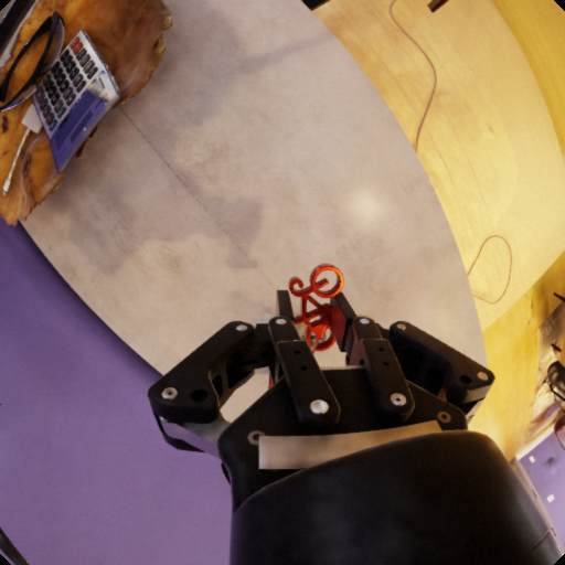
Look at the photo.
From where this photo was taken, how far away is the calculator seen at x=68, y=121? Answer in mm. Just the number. 172
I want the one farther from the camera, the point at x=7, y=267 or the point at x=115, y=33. point at x=7, y=267
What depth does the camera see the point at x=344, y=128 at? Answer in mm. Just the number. 237
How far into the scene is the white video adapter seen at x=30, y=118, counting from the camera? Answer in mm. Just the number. 174
